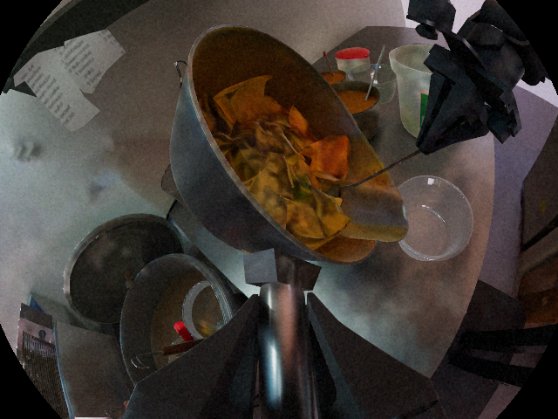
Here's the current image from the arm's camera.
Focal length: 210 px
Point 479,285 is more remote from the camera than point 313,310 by 47.0 cm.
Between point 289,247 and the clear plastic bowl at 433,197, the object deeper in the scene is the clear plastic bowl at 433,197.
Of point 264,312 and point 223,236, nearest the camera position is point 264,312.
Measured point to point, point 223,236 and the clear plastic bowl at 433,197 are 35.6 cm apart.
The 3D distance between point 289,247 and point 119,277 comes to 63.8 cm.
